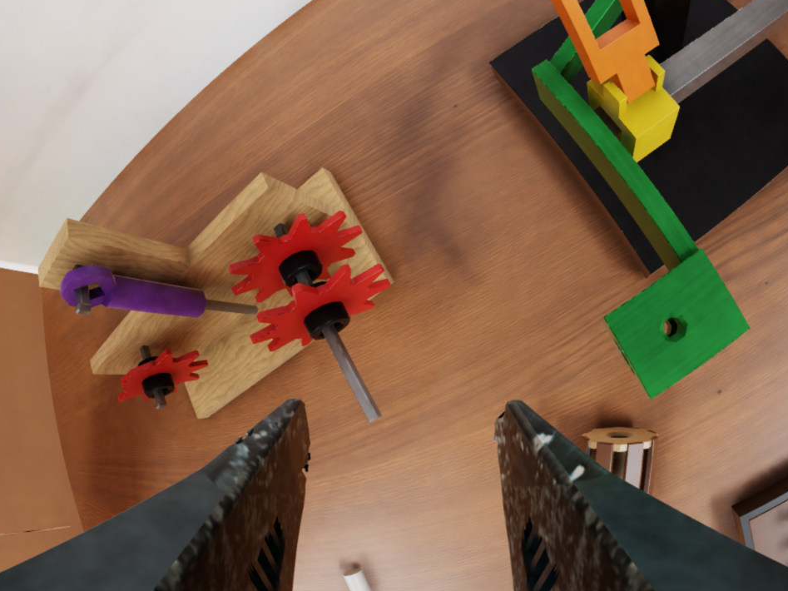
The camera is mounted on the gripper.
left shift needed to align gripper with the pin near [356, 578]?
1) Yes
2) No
1) Yes

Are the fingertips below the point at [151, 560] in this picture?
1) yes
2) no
2) no

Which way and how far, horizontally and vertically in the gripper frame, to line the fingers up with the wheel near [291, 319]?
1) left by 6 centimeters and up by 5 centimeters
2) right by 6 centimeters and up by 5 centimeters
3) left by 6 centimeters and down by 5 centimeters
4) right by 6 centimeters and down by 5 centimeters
3) left by 6 centimeters and down by 5 centimeters

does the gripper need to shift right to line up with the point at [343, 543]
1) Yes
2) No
2) No

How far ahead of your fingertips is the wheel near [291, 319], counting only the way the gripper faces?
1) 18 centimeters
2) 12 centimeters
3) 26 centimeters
2) 12 centimeters

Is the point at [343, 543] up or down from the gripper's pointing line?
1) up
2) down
2) down

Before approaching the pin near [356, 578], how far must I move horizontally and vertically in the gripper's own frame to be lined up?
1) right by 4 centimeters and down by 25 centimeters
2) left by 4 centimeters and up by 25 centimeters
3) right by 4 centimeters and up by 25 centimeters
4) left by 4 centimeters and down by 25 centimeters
4) left by 4 centimeters and down by 25 centimeters

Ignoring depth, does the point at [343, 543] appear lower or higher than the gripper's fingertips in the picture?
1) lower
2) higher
1) lower

